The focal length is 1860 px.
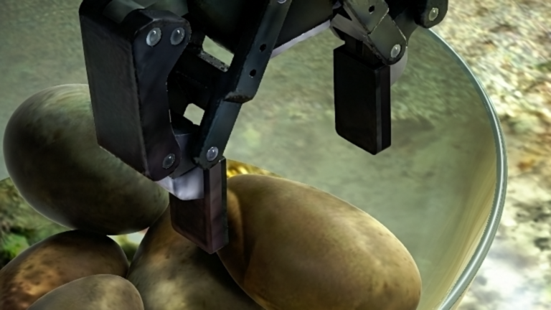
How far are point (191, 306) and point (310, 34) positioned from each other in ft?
0.371

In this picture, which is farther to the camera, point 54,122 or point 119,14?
point 54,122

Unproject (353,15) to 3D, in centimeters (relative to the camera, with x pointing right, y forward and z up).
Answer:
(2.6, 61.8, 4.6)

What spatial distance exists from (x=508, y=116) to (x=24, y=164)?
231 mm

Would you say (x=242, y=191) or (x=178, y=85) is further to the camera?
(x=242, y=191)

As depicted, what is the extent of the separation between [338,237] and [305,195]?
0.083 ft

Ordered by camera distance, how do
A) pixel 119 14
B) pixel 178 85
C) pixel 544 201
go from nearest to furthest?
pixel 119 14 → pixel 178 85 → pixel 544 201

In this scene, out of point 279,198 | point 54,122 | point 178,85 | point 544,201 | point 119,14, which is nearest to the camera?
point 119,14

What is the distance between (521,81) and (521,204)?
91 millimetres

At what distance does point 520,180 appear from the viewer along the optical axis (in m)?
0.796

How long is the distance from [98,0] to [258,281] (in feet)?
0.430

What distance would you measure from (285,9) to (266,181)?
99 mm

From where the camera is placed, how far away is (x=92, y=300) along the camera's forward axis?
0.639 m

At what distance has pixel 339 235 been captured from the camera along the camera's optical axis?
0.644m

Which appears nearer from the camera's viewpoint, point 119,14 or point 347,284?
point 119,14

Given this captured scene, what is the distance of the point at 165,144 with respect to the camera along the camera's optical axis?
0.583 metres

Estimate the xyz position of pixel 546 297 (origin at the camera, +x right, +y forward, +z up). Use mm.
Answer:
(107, 735, -56)

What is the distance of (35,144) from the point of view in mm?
719

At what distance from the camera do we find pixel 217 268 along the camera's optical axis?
0.674 m

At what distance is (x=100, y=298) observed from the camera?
0.641 m

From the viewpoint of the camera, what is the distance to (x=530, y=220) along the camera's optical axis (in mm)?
774

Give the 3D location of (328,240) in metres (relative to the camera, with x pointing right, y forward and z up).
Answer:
(0.018, 0.643, -0.029)

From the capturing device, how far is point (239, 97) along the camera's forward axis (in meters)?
0.594
